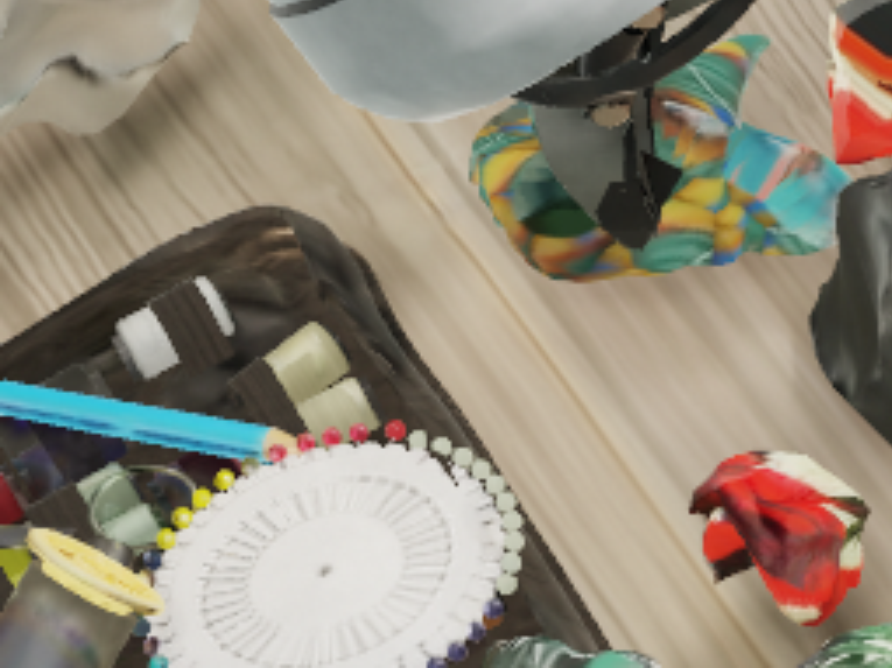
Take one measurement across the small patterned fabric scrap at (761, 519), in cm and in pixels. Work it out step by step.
Real size ≈ 3.8 cm
Opposite edges: (696, 487), (859, 568)
Size in the image = √((859 − 696)² + (568 − 487)²) = 182 px
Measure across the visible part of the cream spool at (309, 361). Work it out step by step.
Real size ≈ 1.6 cm
Opposite edges: (279, 384), (338, 340)
Size in the image = √((338 − 279)² + (384 − 340)²) = 74 px
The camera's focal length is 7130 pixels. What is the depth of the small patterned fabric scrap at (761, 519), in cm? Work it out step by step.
Distance = focal length × real size / size in the image = 7130 × 3.8 / 182 = 148.9 cm
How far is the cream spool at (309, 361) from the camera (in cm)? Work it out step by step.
Distance = focal length × real size / size in the image = 7130 × 1.6 / 74 = 154.2 cm
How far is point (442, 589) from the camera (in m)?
1.485
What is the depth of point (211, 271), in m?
1.600
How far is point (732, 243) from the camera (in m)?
1.563
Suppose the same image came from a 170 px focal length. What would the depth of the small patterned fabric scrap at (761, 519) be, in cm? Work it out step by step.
Distance = focal length × real size / size in the image = 170 × 3.8 / 182 = 3.5 cm
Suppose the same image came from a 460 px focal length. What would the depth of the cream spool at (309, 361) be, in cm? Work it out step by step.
Distance = focal length × real size / size in the image = 460 × 1.6 / 74 = 9.9 cm
